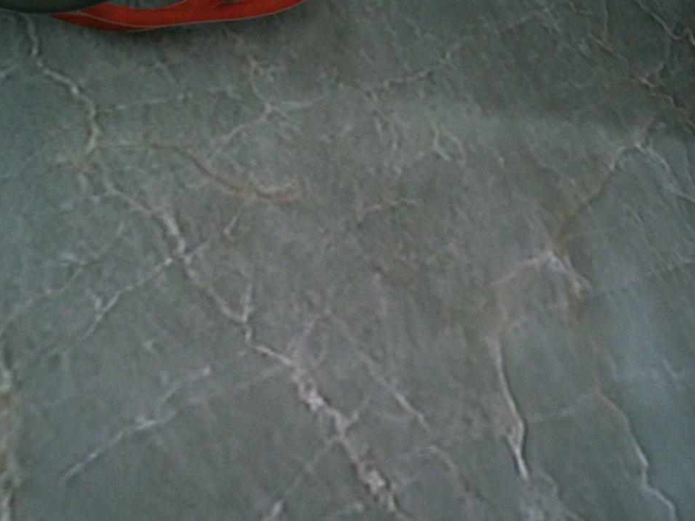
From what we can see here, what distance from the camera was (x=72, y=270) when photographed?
4.52 inches

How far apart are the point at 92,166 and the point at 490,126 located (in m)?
0.08

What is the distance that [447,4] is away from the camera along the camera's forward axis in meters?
0.15

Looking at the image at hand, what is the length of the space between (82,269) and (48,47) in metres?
0.05

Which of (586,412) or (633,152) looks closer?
(586,412)

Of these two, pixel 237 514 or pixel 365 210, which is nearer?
pixel 237 514

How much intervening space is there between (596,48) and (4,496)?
14.4 centimetres

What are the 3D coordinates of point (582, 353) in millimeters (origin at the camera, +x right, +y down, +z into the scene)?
(42, 17, 122)

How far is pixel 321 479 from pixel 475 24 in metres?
0.10

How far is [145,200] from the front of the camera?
0.12m

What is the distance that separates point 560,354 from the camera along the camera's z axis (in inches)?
4.79

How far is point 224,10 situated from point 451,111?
4.9 cm

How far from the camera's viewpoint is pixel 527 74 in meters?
0.15

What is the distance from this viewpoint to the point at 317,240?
12.4 cm

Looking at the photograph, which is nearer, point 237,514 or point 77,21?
point 237,514

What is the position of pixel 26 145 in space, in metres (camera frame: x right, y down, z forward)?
(-0.058, -0.021, 0.123)

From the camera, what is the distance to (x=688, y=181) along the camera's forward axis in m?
0.14

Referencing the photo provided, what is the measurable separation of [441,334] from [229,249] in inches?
1.60

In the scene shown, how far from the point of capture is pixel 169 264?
0.12m

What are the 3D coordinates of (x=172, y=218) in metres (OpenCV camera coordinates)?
(-0.031, -0.007, 0.121)

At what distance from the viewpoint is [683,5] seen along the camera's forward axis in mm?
162
